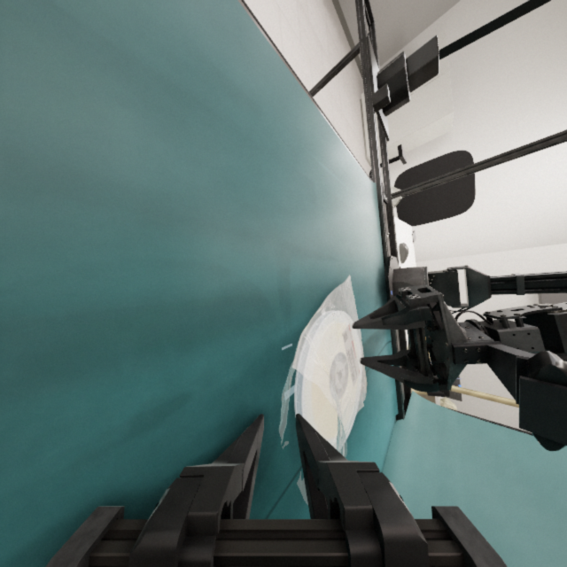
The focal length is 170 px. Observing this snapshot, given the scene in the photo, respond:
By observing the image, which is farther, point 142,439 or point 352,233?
point 352,233

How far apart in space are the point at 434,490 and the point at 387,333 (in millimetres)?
311

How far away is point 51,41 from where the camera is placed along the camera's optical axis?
7.9 cm

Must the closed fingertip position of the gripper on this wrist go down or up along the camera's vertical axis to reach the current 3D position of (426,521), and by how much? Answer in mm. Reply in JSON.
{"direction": "up", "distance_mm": 25}

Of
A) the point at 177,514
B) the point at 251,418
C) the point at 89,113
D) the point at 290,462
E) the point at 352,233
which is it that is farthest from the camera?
the point at 352,233

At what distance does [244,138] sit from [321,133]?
0.191 meters

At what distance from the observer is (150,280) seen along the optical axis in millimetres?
99

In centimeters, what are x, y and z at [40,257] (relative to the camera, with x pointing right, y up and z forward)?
(-10.3, 1.1, 7.2)

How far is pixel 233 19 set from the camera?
16.0cm

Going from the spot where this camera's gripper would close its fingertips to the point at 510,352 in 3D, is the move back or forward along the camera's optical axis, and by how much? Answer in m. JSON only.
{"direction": "forward", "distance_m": 0.028}

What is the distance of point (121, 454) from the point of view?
8.6 centimetres

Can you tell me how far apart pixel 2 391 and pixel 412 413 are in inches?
29.98

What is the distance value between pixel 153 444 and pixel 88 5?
235 millimetres

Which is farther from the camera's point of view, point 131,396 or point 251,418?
point 251,418

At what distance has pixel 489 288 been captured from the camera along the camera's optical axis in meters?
0.392

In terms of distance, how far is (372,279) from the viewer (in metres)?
0.435

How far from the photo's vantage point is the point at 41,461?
0.226ft

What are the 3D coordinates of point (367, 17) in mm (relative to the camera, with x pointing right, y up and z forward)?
(303, 962, 620)

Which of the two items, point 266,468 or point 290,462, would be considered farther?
point 290,462

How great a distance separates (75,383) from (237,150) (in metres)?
0.188

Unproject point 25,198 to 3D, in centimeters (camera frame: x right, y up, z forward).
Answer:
(-10.7, 3.5, 7.1)

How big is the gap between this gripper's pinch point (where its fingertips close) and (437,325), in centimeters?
23.8

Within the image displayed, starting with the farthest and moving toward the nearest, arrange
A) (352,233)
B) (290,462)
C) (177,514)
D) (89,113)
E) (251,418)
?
(352,233) > (290,462) > (251,418) > (89,113) > (177,514)

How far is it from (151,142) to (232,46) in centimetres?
14.5

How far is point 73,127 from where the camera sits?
0.269 feet

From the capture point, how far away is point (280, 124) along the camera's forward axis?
0.201 metres

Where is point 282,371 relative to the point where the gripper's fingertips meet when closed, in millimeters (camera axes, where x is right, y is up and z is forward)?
(1, 31, 30)
